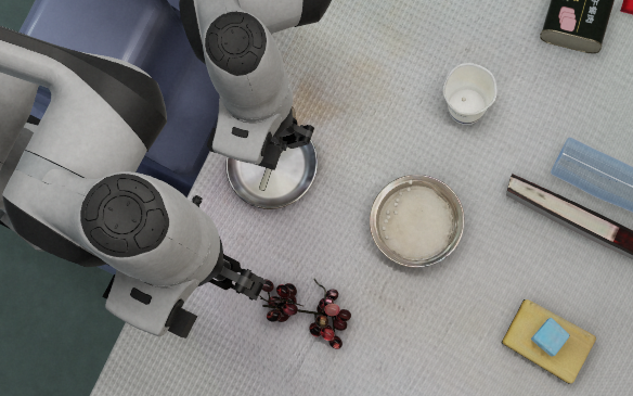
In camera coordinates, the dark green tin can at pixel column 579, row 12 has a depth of 136 cm.
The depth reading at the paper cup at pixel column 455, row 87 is 139 cm.
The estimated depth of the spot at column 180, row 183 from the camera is 178 cm.
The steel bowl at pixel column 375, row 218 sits 135 cm from the camera.
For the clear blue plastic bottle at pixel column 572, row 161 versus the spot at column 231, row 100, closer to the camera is the spot at column 231, row 100.
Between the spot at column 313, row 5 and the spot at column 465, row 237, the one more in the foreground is the spot at column 313, row 5.
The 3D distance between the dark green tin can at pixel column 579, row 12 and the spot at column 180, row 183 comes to 80 cm.
